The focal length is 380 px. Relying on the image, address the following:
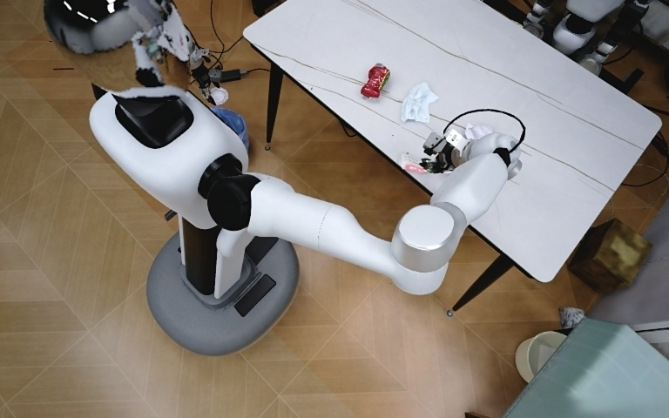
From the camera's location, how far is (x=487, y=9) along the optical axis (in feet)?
4.771

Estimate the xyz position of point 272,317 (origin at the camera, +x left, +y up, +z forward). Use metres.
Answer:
(0.244, -0.425, 1.496)

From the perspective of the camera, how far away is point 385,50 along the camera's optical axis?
1.357 metres

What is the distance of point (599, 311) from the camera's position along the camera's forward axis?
171.5cm

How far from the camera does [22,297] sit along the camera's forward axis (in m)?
1.722

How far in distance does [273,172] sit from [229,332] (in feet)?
2.843

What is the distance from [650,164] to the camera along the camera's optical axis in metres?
2.110

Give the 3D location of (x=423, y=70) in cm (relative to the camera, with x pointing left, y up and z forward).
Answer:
(-31.1, 48.4, 133.1)

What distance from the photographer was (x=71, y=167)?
1973 mm

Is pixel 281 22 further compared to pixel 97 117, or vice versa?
pixel 281 22

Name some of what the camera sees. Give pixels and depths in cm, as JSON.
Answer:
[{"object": "pale blue crumpled tissue", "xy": [421, 112], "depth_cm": 125.4}, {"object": "brown box", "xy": [601, 246], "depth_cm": 170.7}, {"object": "crushed red can", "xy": [368, 91], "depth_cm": 123.9}]

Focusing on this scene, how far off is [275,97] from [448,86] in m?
0.732

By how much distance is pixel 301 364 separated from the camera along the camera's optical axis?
65.36 inches

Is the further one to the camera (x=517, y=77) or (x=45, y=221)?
(x=45, y=221)

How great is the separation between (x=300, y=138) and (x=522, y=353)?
4.868 ft

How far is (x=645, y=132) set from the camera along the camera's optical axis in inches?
49.84

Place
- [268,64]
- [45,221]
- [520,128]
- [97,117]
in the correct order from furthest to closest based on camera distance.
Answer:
[268,64] → [45,221] → [520,128] → [97,117]

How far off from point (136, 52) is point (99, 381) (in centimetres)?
160.4
